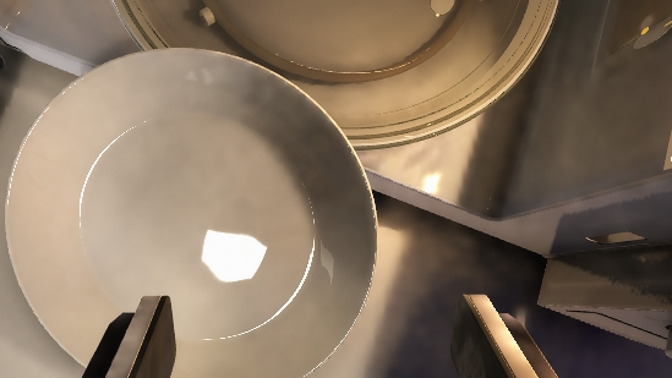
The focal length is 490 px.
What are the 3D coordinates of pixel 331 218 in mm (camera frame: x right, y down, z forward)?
(-3, 15, 254)

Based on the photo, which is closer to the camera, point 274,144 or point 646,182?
point 646,182

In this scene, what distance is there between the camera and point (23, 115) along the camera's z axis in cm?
28.3

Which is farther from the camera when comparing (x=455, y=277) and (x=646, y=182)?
(x=455, y=277)

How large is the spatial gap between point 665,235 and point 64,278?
28.8 centimetres

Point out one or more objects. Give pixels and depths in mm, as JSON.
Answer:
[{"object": "white plate", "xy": [261, 244], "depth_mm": 258}]

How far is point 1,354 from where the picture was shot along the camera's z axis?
0.837 ft

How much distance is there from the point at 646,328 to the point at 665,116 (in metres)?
0.13

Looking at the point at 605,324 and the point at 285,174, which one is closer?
the point at 285,174

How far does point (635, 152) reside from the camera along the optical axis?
19.3 cm

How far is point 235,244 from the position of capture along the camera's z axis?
0.845 feet

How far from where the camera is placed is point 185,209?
0.828 feet

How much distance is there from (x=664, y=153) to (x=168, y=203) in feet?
0.70

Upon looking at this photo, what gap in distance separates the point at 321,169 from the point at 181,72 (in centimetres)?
8.1

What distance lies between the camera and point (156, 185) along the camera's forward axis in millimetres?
249

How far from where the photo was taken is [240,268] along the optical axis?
261 millimetres

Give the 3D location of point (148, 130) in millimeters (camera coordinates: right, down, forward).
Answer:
(-96, -30, 245)

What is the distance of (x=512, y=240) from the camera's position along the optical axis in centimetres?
30.4
